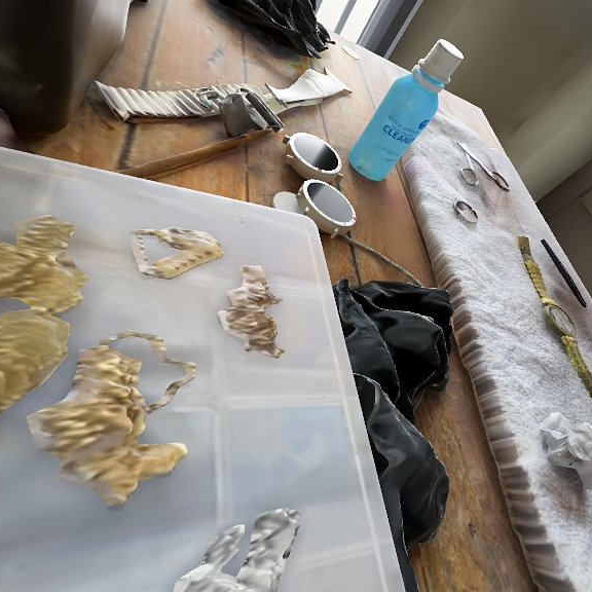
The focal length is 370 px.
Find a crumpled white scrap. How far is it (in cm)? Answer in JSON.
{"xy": [581, 446], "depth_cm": 19.2}
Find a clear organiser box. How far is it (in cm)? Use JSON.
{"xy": [245, 445], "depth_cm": 11.7}
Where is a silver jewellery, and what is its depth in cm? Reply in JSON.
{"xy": [270, 555], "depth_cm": 10.3}
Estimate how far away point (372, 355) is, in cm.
18.3
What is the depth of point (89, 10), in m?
0.176
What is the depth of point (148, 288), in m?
0.131
